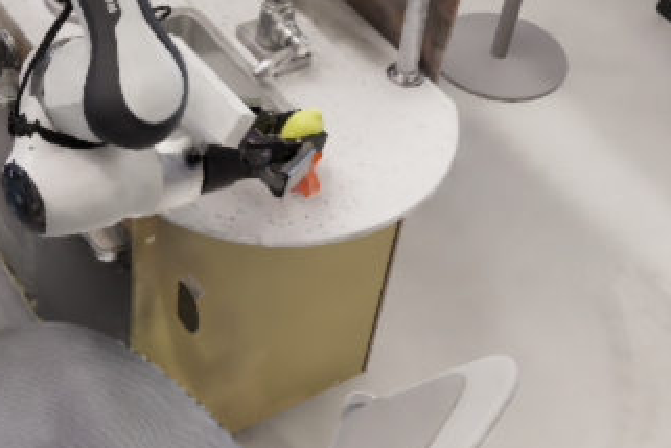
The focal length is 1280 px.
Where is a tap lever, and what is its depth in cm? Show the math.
Location: (291, 47)
Endpoints: (258, 79), (303, 34)
Size in pixels = √((303 - 258)² + (79 - 34)²) = 64 px
True size ≈ 7.3 cm
Distance = focal length · true size / size in pixels = 1280 · 7.3 / 64 = 146.0 cm
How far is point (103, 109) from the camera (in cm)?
106.3
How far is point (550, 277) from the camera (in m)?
2.043
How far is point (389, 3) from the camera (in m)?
1.524
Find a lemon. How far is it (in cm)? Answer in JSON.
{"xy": [304, 118], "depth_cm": 131.6}
